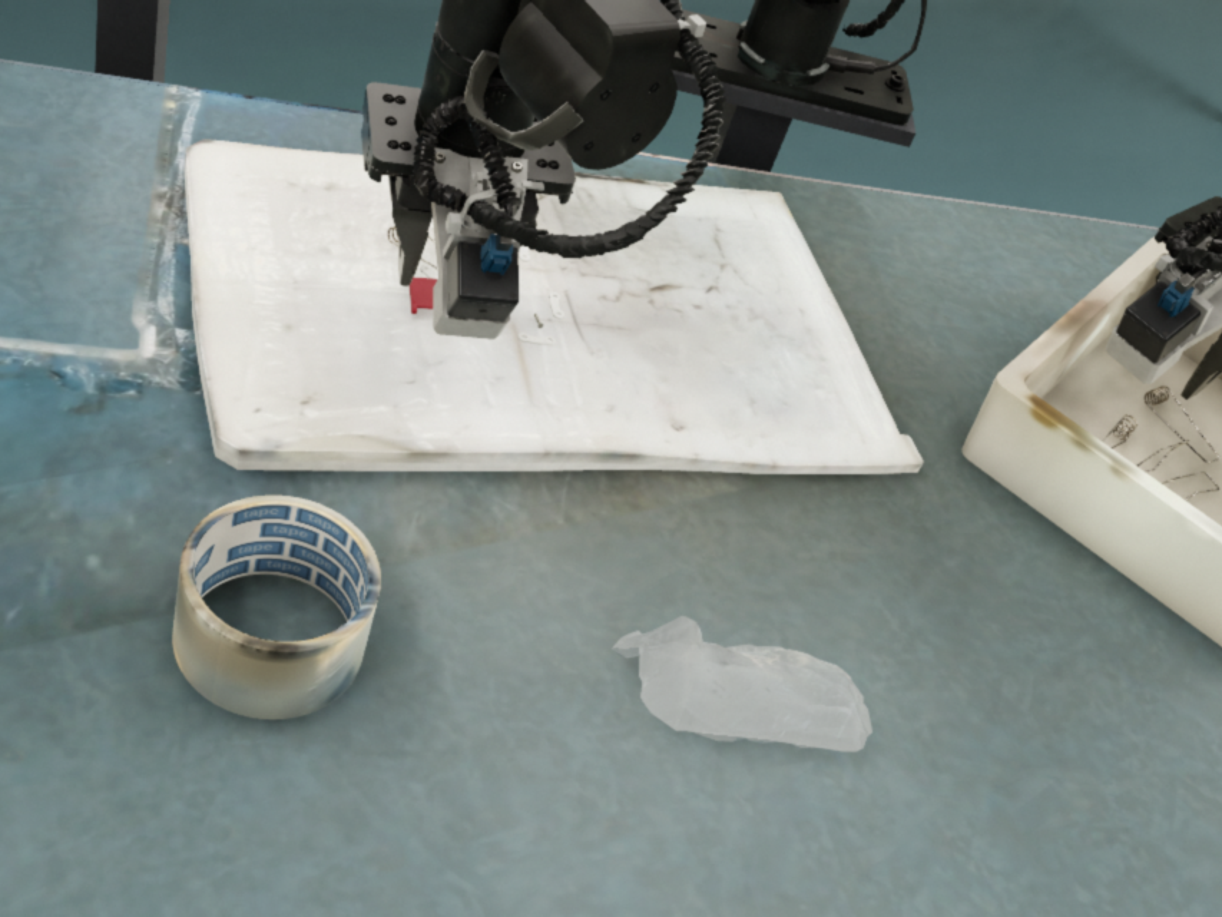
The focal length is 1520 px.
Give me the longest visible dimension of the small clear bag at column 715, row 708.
~12cm
